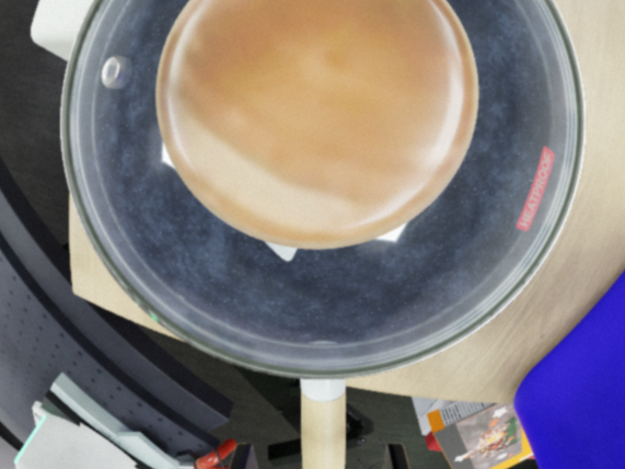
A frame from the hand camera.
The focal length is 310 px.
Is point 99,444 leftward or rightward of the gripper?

left

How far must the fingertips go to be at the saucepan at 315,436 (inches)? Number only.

0.5

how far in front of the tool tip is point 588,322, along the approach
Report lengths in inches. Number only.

3.3

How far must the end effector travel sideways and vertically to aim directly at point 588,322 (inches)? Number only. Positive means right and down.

[8.9, 0.0]

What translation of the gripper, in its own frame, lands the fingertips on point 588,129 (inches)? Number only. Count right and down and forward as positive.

[7.2, -5.9, 2.9]

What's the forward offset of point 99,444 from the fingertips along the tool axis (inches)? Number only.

2.8

